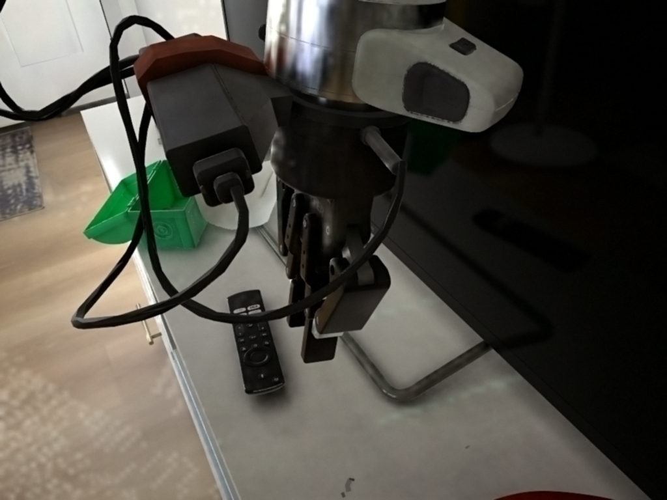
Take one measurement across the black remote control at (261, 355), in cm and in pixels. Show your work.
True size ≈ 3.9 cm
Endpoints: (239, 360), (277, 353)
Apparent size = √((277 − 239)² + (360 − 353)²) = 39 px
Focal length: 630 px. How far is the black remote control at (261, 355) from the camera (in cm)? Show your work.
Depth = focal length × true size ÷ apparent size = 630 × 3.9 ÷ 39 = 63.0 cm
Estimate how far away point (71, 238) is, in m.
2.040
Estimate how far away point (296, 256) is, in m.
0.404
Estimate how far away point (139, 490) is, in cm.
124.5
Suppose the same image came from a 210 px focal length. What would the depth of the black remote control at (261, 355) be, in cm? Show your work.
Depth = focal length × true size ÷ apparent size = 210 × 3.9 ÷ 39 = 21.0 cm
